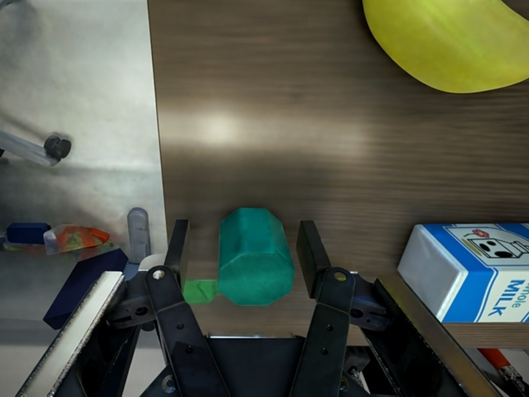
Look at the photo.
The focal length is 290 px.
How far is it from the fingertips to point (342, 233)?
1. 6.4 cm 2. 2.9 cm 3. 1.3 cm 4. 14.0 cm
1
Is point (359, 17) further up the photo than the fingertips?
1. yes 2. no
1
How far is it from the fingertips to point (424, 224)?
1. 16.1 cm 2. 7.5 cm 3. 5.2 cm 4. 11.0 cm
4
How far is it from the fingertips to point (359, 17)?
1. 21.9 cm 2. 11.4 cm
2
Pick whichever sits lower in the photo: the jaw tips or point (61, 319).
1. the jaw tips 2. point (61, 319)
2
